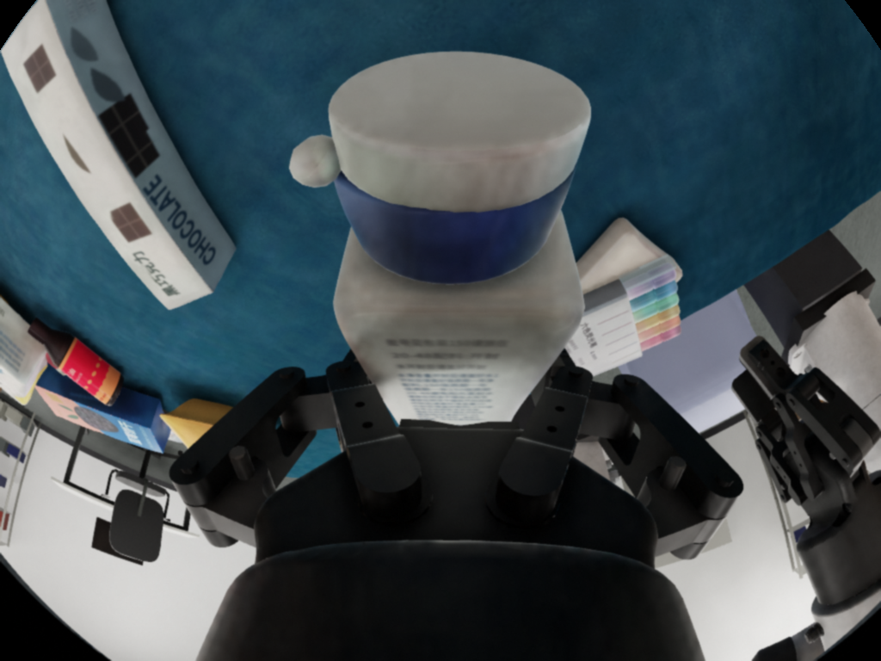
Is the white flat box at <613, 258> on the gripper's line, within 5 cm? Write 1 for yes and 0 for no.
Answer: 0
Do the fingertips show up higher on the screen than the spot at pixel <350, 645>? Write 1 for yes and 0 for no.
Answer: 1
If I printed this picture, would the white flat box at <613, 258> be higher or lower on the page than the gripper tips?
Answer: higher
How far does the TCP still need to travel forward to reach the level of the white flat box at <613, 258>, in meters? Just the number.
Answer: 0.084
